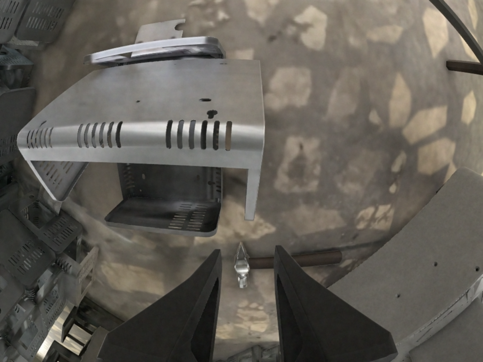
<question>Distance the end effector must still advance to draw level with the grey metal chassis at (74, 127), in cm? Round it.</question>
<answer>6 centimeters</answer>
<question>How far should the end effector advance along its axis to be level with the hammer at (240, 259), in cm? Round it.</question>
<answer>22 centimeters</answer>
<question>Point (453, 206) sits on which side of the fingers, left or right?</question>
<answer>right</answer>
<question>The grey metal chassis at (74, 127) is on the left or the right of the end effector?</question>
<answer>left</answer>
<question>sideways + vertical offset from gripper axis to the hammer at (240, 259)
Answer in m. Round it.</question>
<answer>0.01 meters to the left; 0.23 meters down</answer>
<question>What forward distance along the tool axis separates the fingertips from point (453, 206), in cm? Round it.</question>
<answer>15 centimeters</answer>
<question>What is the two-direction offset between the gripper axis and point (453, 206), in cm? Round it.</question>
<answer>37 centimeters to the right; 7 centimeters down</answer>
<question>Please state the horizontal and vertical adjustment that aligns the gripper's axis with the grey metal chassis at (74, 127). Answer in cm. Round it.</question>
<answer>15 centimeters to the left; 6 centimeters up</answer>
